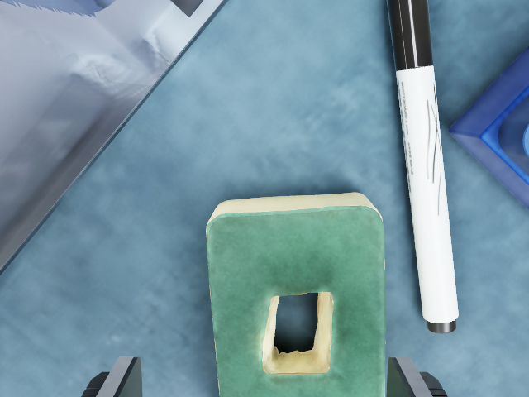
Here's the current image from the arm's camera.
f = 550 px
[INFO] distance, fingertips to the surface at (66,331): 0.11 m.
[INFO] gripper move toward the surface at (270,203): 0.00 m right / 0.05 m up / 0.05 m forward.
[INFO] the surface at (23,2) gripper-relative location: 0.17 m left / 0.16 m up / 0.23 m forward.
